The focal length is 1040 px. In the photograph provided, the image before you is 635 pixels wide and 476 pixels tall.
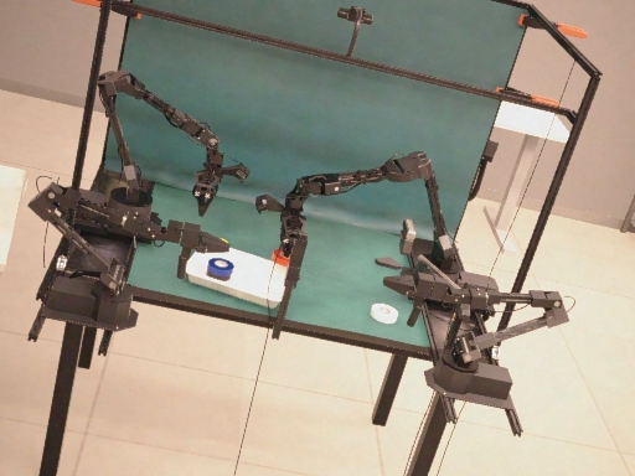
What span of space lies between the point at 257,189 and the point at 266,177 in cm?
4.7

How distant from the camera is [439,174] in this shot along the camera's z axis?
11.323 ft

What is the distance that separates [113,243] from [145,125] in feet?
1.751

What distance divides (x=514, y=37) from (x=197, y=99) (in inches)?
39.92

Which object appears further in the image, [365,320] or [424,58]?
[424,58]

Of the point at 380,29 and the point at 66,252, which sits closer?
the point at 66,252

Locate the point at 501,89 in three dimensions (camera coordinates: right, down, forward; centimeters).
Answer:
(58.5, -47.1, 331.2)

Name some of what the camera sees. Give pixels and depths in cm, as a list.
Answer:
- white tape [386, 316]: 293.0 cm
- blue tape [222, 269]: 288.8 cm

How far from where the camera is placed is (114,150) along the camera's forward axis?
336.1 cm

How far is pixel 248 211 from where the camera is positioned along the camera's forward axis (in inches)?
133.73

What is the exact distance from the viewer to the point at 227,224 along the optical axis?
326.3cm

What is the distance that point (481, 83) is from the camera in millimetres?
3325

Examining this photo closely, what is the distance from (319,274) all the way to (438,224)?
383 mm

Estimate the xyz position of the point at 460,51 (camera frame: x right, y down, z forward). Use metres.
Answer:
(0.450, -0.587, 3.278)

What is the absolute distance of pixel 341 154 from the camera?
340.7 cm

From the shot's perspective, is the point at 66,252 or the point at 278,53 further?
the point at 278,53

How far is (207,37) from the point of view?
3227 mm

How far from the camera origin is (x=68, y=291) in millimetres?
2499
